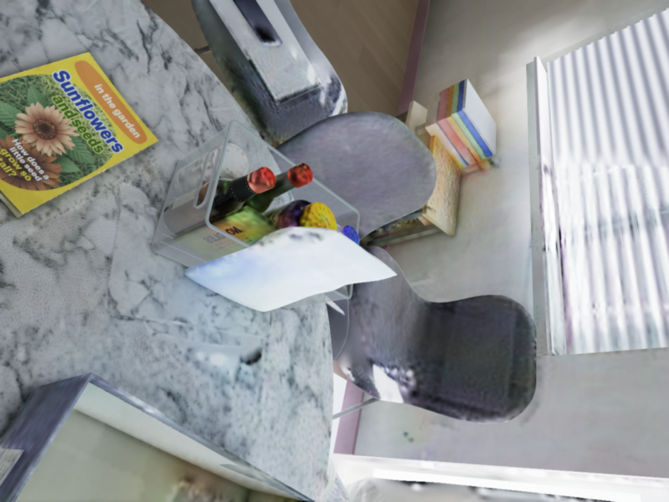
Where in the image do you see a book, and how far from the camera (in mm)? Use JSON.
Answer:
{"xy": [471, 101], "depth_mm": 1972}

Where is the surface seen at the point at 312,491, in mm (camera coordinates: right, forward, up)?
(-33, 696, -358)

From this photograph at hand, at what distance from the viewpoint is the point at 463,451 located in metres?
1.47

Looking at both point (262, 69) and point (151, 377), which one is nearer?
point (151, 377)

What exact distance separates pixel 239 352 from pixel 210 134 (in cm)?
32.4

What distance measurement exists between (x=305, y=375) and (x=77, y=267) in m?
0.37

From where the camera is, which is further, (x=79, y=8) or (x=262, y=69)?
(x=262, y=69)

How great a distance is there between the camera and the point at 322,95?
4.704 feet

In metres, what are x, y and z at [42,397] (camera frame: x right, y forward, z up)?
(-0.266, 0.426, -0.133)

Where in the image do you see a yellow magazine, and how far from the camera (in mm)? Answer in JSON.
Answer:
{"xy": [41, 151], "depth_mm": 498}

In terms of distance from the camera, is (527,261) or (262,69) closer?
(262,69)

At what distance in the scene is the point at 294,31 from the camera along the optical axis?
1.41 m

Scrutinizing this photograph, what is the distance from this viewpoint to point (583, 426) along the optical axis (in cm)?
129.5

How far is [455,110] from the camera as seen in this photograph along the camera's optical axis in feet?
6.33

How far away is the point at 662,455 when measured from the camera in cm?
115.1

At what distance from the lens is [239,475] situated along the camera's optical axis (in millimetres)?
524

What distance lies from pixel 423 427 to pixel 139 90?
139.7cm

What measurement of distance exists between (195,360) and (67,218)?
0.741ft

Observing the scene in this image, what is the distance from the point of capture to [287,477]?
2.191ft
